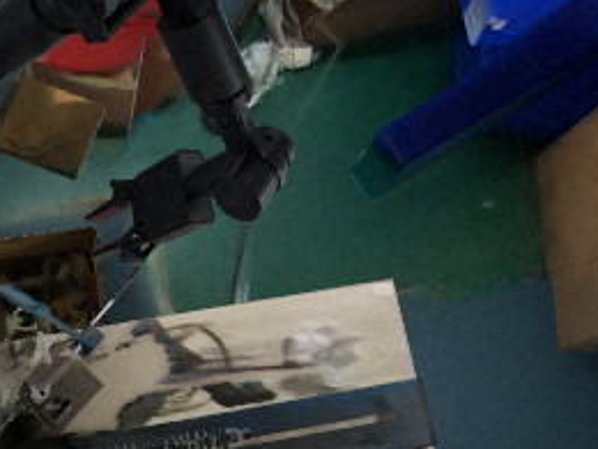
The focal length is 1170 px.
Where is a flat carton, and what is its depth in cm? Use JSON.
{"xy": [42, 118], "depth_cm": 213.3}
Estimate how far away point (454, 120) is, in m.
2.446
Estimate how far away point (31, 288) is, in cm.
239.2
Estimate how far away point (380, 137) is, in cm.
243.0
